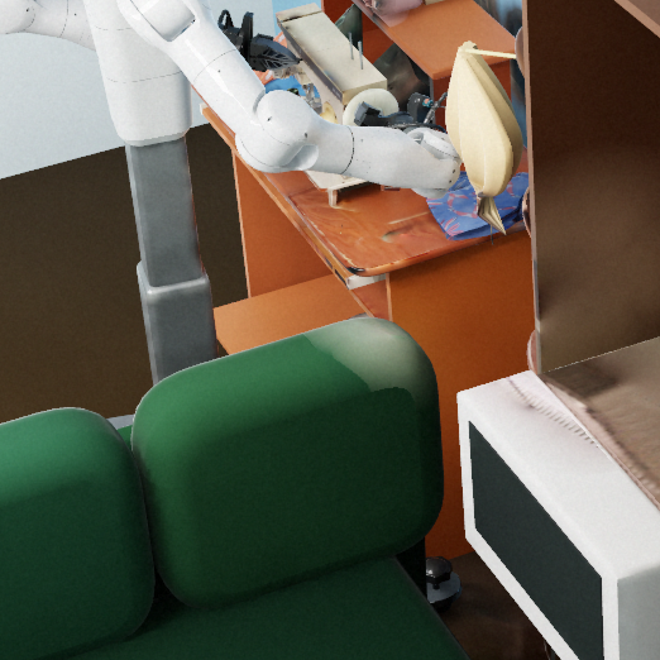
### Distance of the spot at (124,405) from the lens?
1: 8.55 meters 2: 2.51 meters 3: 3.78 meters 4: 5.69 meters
4

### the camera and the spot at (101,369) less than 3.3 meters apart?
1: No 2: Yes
1

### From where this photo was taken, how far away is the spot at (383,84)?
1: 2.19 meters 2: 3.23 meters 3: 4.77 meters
3

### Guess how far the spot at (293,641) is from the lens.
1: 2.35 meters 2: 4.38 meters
2

